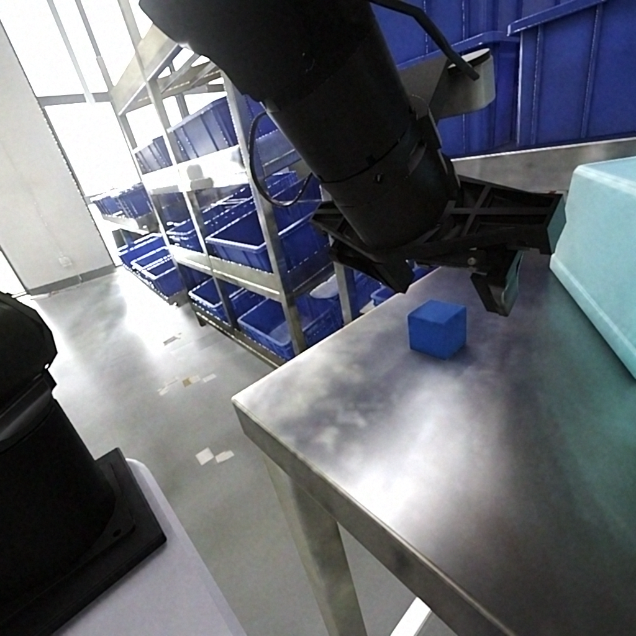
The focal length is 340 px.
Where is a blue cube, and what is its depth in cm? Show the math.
Position in the image: (440, 334)
Opposite edges: (408, 329), (466, 329)
Size in the image = 466 − 408 = 58 px
True size ≈ 4.7 cm
Distance from the camera = focal length × true size ÷ size in the image = 340 × 4.7 ÷ 58 = 27.6 cm
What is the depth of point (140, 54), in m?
1.314
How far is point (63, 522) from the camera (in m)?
0.189
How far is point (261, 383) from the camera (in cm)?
29.2
